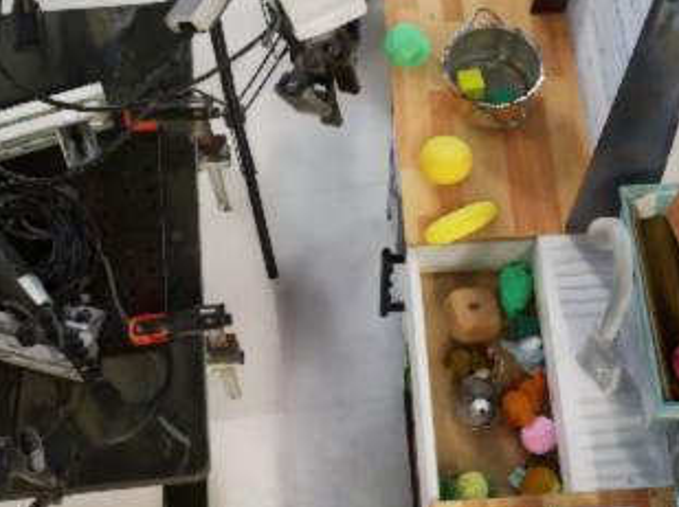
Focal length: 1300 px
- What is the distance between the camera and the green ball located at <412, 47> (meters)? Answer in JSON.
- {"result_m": 1.66}
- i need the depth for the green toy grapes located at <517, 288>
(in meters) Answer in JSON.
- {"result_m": 1.64}
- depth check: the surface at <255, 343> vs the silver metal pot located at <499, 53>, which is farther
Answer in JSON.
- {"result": "surface at <255, 343>"}
